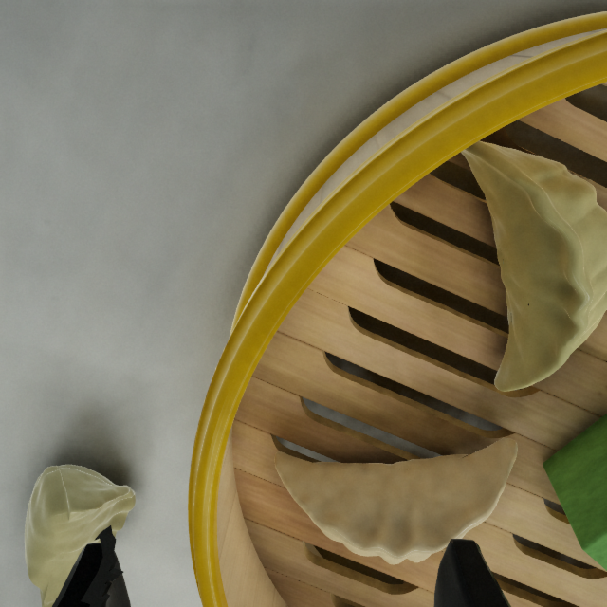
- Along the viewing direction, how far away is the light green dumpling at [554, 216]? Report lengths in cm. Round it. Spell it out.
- Thirteen centimetres
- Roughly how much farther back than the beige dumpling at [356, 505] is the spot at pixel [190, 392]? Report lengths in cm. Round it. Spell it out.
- Four centimetres
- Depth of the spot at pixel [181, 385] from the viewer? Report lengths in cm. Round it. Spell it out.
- Twenty-one centimetres
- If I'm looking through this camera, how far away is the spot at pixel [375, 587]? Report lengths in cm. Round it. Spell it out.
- Twenty centimetres
